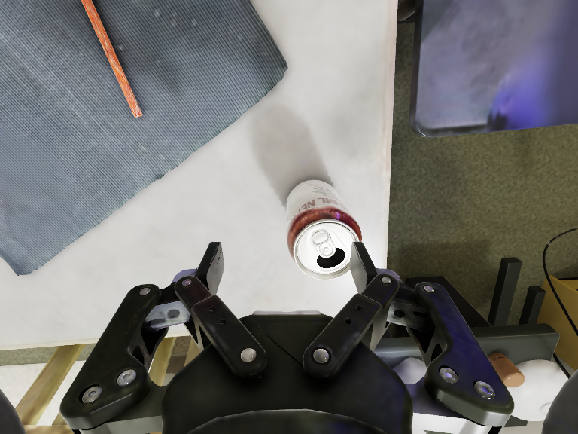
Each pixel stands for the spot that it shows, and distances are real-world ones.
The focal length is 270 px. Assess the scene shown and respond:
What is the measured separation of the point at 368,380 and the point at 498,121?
14.21 inches

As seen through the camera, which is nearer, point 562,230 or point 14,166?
point 14,166

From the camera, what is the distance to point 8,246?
343 mm

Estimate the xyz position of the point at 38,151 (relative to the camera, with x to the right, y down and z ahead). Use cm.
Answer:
(-28.5, -7.4, 30.1)

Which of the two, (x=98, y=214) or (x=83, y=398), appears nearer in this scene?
(x=83, y=398)

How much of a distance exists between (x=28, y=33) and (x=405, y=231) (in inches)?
47.78

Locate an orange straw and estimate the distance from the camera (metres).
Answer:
[132,99], 0.276 metres

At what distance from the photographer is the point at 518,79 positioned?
301 millimetres

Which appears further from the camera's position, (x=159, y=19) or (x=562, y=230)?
(x=562, y=230)

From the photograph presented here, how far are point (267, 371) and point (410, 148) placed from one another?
111.4cm

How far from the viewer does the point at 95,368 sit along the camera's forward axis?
91mm

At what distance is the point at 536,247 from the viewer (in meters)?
1.202

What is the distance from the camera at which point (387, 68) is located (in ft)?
0.911

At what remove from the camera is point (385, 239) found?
0.347 m

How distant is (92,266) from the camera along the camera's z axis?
0.357m

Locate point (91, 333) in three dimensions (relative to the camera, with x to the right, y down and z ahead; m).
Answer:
(-0.296, 0.174, 0.397)

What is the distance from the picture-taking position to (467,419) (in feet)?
0.276
